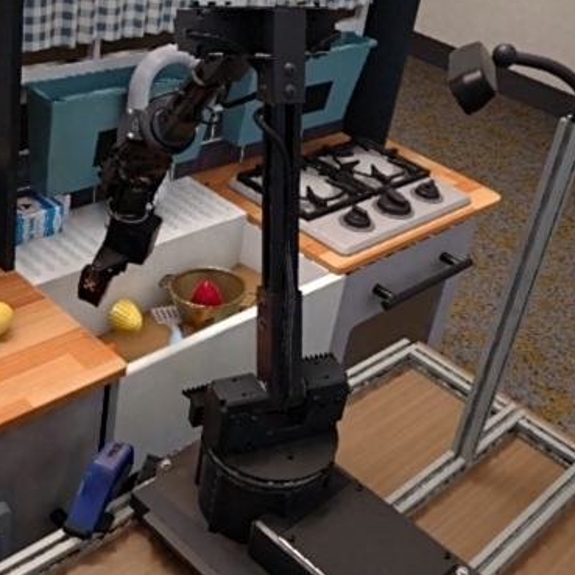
Along the viewing direction, how far away is the spot at pixel column 123, row 421?

0.923 meters

How long would a straight line from the spot at pixel column 161, row 292 to the spot at pixel column 455, row 454 be?

0.453 meters

Estimate the real-world distance between the spot at pixel column 31, row 312 and the spot at pixel column 529, row 321.

1.426 meters

Looking at this photo, would you say the spot at pixel column 354, row 262 is nearer to the camera than the spot at pixel column 31, row 312?

no

